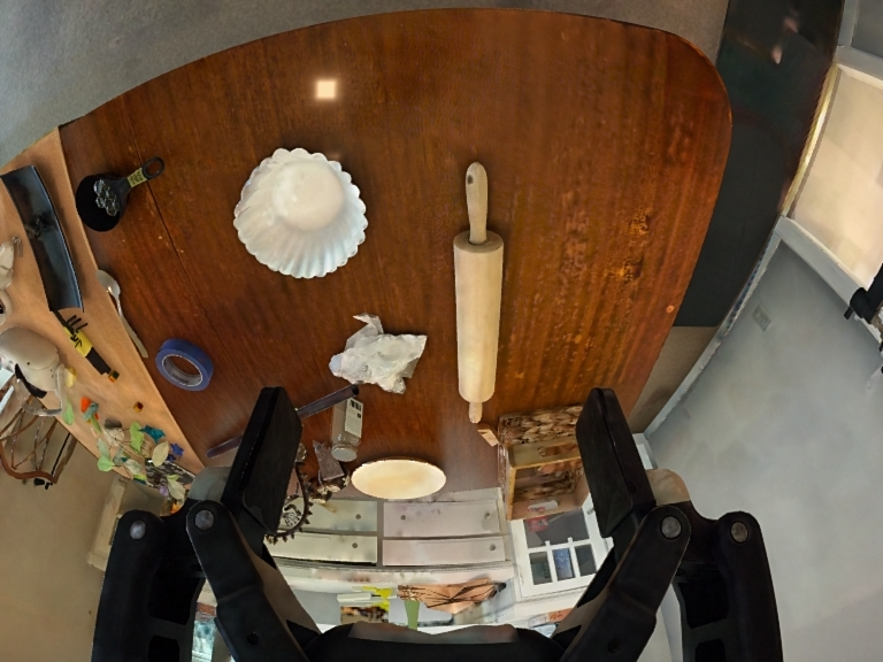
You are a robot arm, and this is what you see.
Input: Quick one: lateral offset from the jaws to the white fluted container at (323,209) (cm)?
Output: 13.7 centimeters left
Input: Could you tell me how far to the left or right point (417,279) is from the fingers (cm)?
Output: 3.0 centimeters left
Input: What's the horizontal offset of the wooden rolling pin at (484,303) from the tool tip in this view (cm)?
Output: 5.2 centimeters right
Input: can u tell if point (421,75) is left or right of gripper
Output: Left
